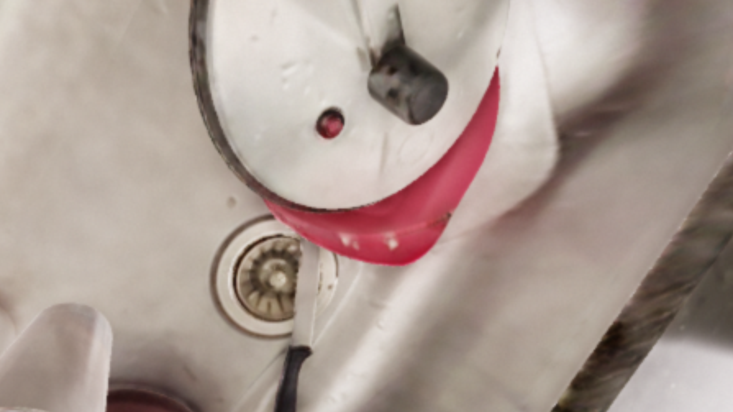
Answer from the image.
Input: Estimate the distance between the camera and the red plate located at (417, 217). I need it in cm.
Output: 31.0
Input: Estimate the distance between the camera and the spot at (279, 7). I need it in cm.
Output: 18.5
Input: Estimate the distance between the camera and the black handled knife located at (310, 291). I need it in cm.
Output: 29.4
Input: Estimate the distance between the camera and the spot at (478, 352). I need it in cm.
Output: 25.6
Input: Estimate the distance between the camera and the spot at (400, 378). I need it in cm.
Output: 28.6
